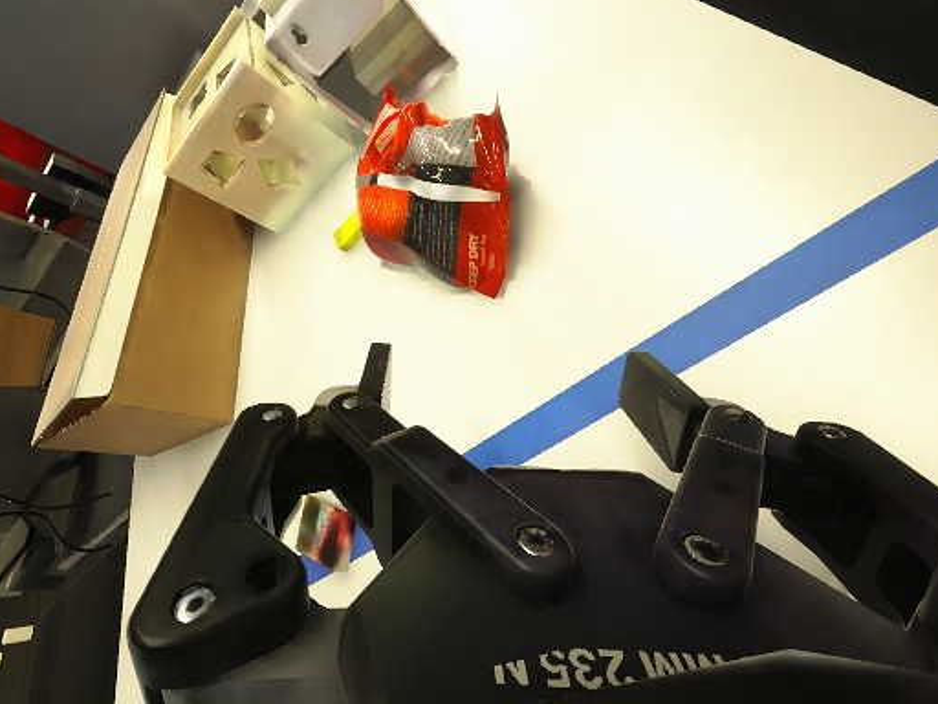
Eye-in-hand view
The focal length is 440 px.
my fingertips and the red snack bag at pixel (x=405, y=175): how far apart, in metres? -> 0.179
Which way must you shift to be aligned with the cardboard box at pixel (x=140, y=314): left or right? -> left
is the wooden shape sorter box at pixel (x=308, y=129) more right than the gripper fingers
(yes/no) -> no
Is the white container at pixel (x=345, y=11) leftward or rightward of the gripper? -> left
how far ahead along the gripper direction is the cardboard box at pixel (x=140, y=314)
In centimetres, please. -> 25.0
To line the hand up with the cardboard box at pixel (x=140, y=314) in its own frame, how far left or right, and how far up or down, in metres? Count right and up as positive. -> -0.303, -0.079
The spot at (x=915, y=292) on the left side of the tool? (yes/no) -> no
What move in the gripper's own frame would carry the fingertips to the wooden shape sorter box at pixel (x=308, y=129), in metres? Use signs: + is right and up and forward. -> -0.144, 0.093, 0.338
